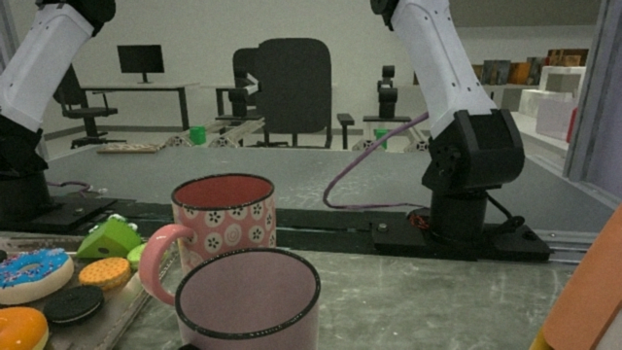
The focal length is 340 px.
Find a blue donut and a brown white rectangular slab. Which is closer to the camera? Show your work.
Blue donut: at (41, 275), depth ≈ 32.7 cm
Brown white rectangular slab: at (150, 150), depth ≈ 87.8 cm
Comparison: 32.7 < 87.8
Closer to the camera: blue donut
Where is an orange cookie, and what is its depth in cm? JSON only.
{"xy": [103, 271], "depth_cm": 35.4}
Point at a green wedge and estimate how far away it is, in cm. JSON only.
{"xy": [116, 227], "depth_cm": 38.3}
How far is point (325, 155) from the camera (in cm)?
84.6
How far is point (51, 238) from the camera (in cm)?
42.4
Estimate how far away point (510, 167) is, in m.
0.36
